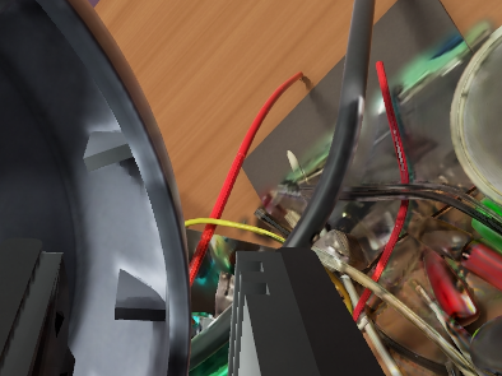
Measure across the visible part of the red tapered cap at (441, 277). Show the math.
True span ≈ 3.6 cm
Endpoints: (427, 253), (469, 323)
Span in the image = √((469 − 427)² + (323 − 253)²) = 82 px
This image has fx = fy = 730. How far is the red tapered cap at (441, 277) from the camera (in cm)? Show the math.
Depth = focal length × true span / span in the image = 730 × 3.6 / 82 = 32.0 cm
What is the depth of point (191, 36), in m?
0.497
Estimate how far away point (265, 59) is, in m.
0.447
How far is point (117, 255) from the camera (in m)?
0.085
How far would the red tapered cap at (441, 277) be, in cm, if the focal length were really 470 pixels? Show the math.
Depth = focal length × true span / span in the image = 470 × 3.6 / 82 = 20.6 cm
